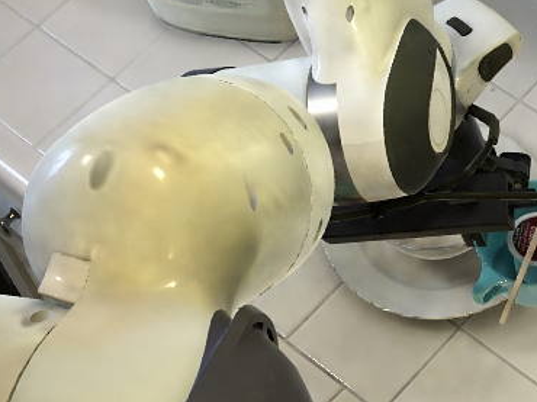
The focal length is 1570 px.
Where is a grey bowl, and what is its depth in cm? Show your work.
Location: (437, 254)
Endpoints: (395, 247), (465, 251)
Size in the image = √((465 − 395)² + (251 − 247)²) = 70 px
Actual size ≈ 6.1 cm
Distance = focal length × actual size / size in the image = 1570 × 6.1 / 70 = 136.8 cm
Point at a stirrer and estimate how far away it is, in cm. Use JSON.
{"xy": [520, 279], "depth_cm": 121.5}
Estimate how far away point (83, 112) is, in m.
1.529
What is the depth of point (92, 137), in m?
0.637
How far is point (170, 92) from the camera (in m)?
0.682
